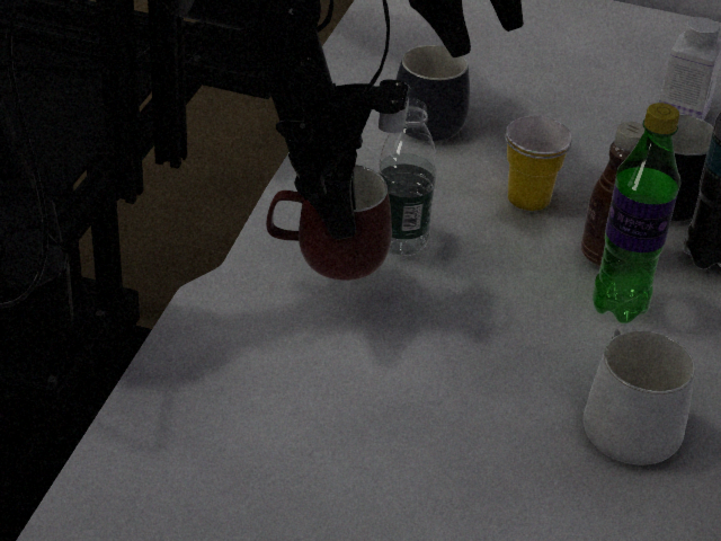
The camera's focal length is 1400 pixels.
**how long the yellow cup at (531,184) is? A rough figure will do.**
Around 0.1 m.

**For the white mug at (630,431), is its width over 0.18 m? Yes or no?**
No.

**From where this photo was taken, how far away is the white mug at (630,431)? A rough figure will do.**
Around 1.2 m.

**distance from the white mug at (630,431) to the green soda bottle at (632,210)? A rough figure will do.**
Around 0.2 m.

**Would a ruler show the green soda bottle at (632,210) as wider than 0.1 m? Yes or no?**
No.

